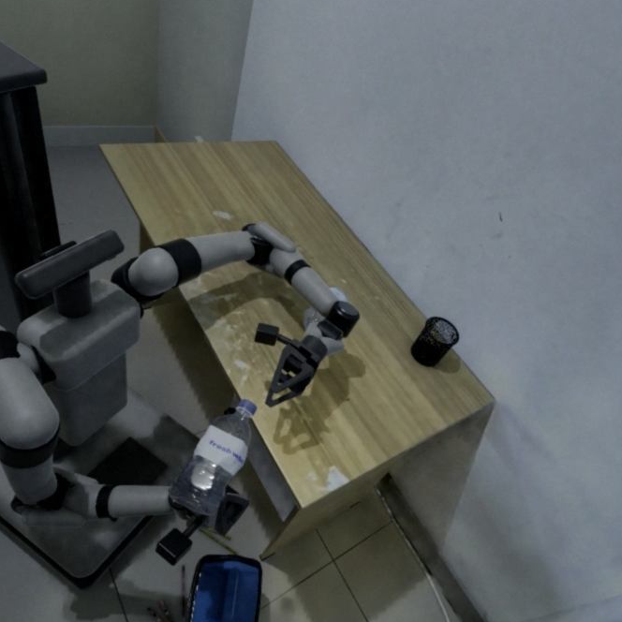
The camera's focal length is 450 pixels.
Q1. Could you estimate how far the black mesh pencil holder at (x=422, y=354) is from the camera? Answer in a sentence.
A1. The camera sees the black mesh pencil holder at (x=422, y=354) at a depth of 1.144 meters.

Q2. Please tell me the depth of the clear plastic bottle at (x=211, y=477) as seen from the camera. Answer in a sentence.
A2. In this image, the depth of the clear plastic bottle at (x=211, y=477) is roughly 0.690 meters.

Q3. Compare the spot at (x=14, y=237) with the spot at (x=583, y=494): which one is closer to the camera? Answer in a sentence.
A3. Depth-wise, of the spot at (x=14, y=237) and the spot at (x=583, y=494), the nearer is the spot at (x=14, y=237).

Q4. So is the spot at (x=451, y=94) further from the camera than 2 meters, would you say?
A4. no

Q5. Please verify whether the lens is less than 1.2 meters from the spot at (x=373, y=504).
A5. no

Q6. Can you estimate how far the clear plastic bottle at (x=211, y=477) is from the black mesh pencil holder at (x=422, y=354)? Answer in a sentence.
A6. The 3D distance between the black mesh pencil holder at (x=422, y=354) and the clear plastic bottle at (x=211, y=477) comes to 0.646 meters.

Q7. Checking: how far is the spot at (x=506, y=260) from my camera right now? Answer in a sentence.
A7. Along the camera's viewing axis, the spot at (x=506, y=260) is 1.045 meters out.

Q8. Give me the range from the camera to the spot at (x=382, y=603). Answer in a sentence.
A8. The estimated depth of the spot at (x=382, y=603) from the camera is 1.416 meters.

